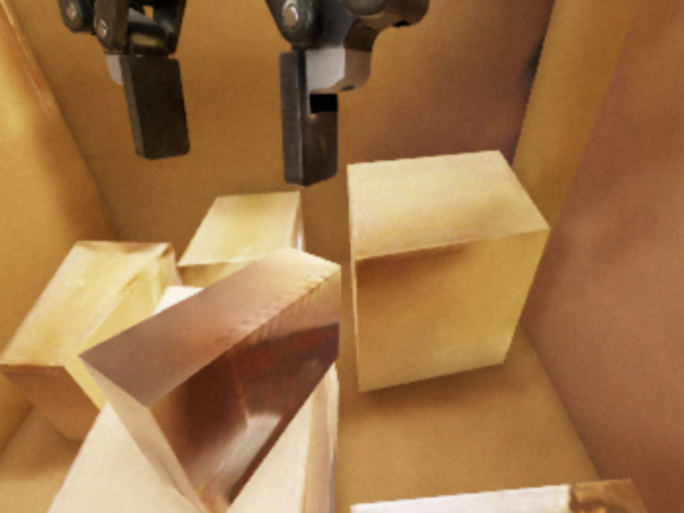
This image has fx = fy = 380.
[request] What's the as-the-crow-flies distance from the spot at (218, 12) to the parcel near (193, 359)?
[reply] 0.38 meters
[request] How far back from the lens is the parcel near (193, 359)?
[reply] 0.15 meters
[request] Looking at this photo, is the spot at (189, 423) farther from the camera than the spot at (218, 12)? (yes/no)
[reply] no
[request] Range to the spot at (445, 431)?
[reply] 0.38 meters
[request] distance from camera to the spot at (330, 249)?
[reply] 0.58 meters
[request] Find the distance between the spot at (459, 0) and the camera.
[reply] 0.37 meters
